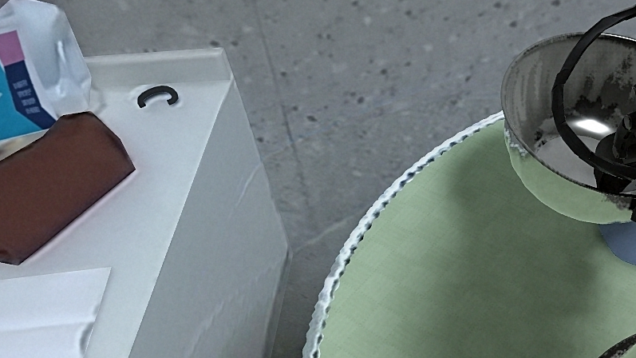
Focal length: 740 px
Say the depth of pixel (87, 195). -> ~0.833 m
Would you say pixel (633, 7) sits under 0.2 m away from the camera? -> no
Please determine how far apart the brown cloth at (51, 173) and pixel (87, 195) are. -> ~0.071 m
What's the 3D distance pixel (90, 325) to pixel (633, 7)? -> ~0.549 m
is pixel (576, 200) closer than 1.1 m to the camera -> yes
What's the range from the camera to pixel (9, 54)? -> ~0.903 m
